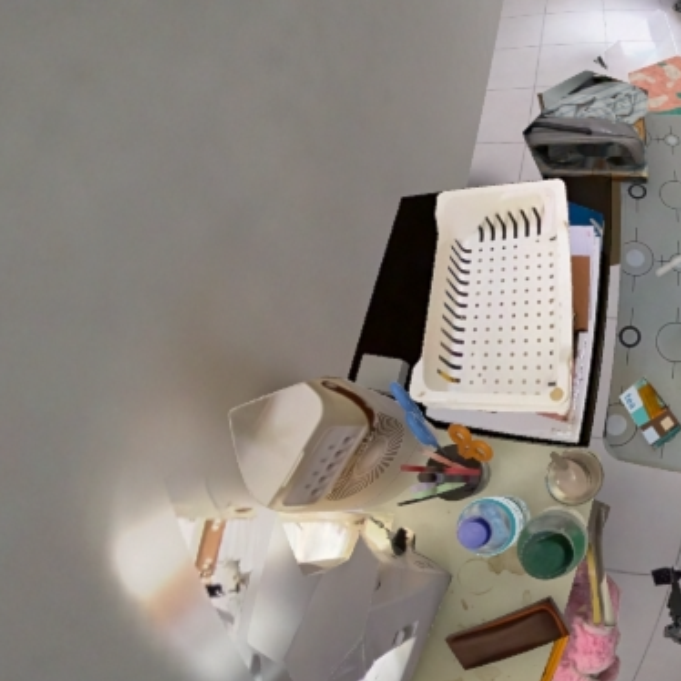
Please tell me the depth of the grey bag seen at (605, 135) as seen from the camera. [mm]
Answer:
644 millimetres
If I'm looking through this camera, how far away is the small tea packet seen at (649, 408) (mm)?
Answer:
502 millimetres
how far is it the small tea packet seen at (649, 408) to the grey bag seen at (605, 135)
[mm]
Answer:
549 millimetres
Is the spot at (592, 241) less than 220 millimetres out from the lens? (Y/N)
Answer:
N
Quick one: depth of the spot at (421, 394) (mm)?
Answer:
477 millimetres
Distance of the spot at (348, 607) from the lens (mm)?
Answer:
465 millimetres
